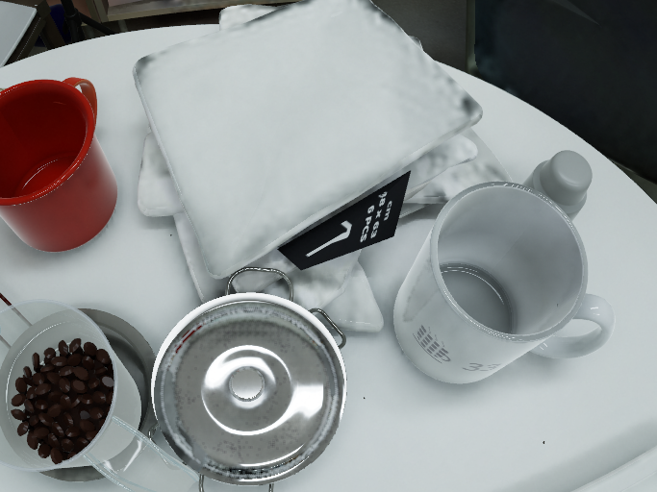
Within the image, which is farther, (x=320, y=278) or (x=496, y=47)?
(x=496, y=47)

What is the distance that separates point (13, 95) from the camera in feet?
0.996

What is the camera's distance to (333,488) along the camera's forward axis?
0.300 metres

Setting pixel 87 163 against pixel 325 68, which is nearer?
pixel 87 163

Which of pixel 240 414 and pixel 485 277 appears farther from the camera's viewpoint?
pixel 485 277

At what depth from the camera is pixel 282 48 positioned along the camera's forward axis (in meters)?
0.334

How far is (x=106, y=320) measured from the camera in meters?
0.303

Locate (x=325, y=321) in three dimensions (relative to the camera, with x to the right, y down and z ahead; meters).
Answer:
(-0.001, 0.043, 0.324)

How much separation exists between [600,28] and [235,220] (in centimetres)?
75.9

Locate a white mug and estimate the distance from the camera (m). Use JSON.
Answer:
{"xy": [509, 233], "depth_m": 0.310}

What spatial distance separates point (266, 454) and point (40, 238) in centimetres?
19.3

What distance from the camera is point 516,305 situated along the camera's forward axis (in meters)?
0.340

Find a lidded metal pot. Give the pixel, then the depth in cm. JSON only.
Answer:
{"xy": [213, 403], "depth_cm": 26.4}

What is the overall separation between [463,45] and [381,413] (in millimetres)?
1308

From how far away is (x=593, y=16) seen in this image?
2.610ft

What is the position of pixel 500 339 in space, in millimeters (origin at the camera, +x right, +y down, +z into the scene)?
(77, 42, 241)

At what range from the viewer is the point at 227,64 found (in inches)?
13.09

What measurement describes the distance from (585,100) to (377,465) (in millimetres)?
637

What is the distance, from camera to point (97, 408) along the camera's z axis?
0.270 meters

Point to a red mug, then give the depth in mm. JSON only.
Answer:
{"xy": [23, 180], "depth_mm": 360}
